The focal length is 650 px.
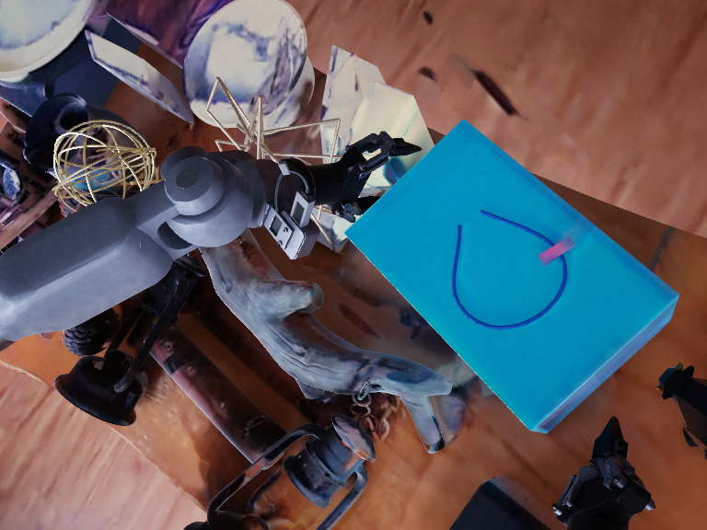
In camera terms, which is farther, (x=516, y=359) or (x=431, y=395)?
(x=431, y=395)

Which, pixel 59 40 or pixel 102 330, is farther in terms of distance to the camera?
pixel 59 40

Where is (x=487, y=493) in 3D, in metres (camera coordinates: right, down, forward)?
(0.149, 0.255, 0.729)

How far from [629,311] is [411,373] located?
302 mm

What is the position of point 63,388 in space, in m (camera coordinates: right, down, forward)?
(-0.445, 0.190, 1.003)

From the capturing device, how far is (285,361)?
0.94 meters

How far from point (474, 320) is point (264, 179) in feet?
0.96

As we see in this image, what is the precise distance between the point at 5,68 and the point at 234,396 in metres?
0.80

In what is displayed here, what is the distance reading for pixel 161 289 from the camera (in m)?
1.05

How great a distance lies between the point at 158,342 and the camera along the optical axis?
3.479 ft

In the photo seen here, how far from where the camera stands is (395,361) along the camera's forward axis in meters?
0.91

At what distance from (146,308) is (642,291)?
0.72 meters

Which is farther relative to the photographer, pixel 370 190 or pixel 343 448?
pixel 370 190

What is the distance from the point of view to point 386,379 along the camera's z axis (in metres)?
0.90

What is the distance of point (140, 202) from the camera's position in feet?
2.15

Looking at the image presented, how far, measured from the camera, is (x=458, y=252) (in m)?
0.79

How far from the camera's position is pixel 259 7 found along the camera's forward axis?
109.1 cm
